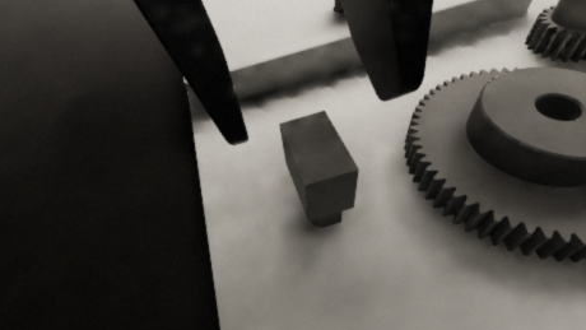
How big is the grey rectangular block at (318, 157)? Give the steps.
Real span ≈ 2.9 cm
Edges: (303, 116), (341, 215)
Span in pixels = √((341 − 303)² + (215 − 116)²) = 106 px
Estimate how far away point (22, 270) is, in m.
0.104
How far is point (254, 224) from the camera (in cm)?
9.3
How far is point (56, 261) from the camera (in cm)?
10.4
